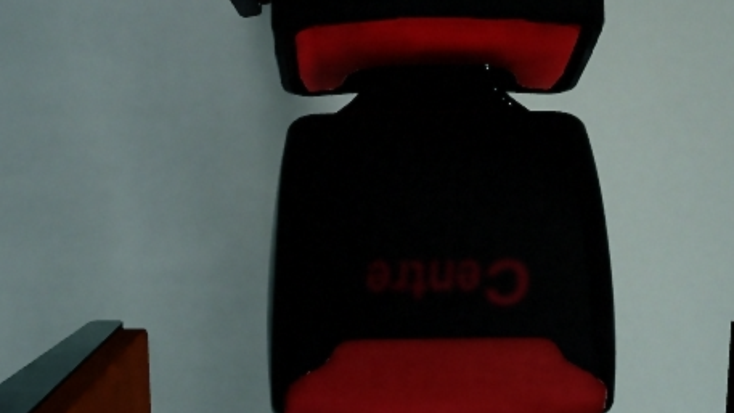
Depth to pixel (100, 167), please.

28.1 centimetres

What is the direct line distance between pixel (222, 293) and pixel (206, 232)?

2.0 centimetres

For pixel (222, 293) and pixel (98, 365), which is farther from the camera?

pixel (222, 293)

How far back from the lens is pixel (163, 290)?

27.4 centimetres

